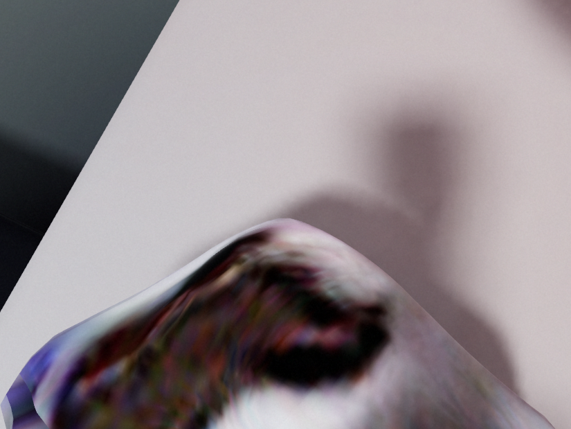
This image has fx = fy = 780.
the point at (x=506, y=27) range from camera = 37 centimetres
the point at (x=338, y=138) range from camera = 37 centimetres
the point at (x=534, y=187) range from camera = 34 centimetres
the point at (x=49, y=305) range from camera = 38 centimetres
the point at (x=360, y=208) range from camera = 36 centimetres
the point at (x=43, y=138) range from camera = 96 centimetres
